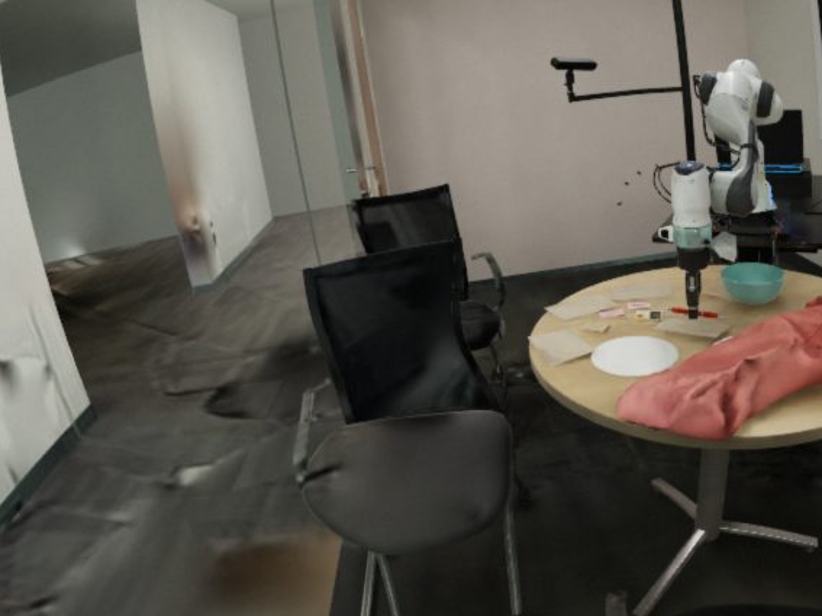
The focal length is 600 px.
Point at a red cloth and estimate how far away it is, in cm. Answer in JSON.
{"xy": [738, 370], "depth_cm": 98.1}
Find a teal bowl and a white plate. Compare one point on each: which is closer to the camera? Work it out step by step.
Teal bowl: at (735, 276), depth ≈ 151.0 cm
White plate: at (625, 351), depth ≈ 126.4 cm
Compare the depths: 126.4 < 151.0
Closer to the camera: white plate
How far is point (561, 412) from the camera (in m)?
2.426
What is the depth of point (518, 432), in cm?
233.2
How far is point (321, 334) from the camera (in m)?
1.566
